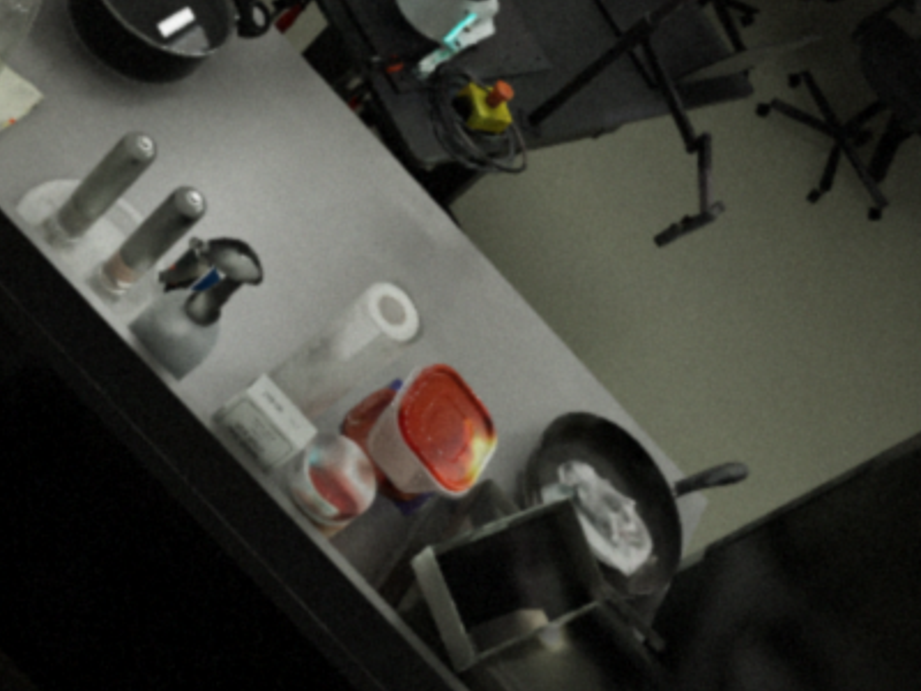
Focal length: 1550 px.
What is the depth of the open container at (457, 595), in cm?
212.6
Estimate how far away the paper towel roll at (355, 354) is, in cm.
203.6
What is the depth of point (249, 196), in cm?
234.5
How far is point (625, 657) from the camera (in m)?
2.15
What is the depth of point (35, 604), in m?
2.50
